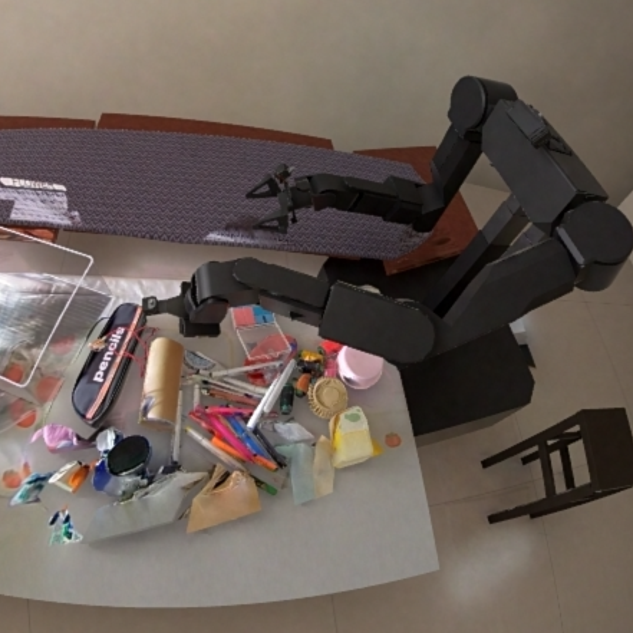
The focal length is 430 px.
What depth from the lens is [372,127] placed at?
1842 millimetres

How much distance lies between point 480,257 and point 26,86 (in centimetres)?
181.4

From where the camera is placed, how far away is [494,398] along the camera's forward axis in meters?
1.177

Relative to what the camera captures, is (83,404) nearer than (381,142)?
Yes

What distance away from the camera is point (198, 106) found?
1620mm

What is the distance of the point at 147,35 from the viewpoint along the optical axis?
50.81 inches

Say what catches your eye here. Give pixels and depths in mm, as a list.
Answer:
- black stool [622,472]: 889 mm
- black pencil case [112,372]: 692 mm
- yellow container [352,435]: 758 mm
- clear plastic bin [9,343]: 702 mm

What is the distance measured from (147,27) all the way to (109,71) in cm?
24.4

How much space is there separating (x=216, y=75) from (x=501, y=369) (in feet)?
4.940

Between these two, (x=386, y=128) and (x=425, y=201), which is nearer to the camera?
(x=425, y=201)

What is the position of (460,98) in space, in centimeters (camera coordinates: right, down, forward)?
(31.0, -46.2, 80.8)

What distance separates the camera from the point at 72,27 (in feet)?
3.862

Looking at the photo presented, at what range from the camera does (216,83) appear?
5.054ft

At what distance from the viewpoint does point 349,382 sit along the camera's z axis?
0.854 metres

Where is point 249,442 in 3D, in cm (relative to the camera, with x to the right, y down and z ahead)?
(-11.9, 22.5, 74.1)

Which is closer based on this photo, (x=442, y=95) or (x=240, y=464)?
(x=240, y=464)

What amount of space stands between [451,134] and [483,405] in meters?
0.734

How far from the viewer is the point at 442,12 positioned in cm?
135.9
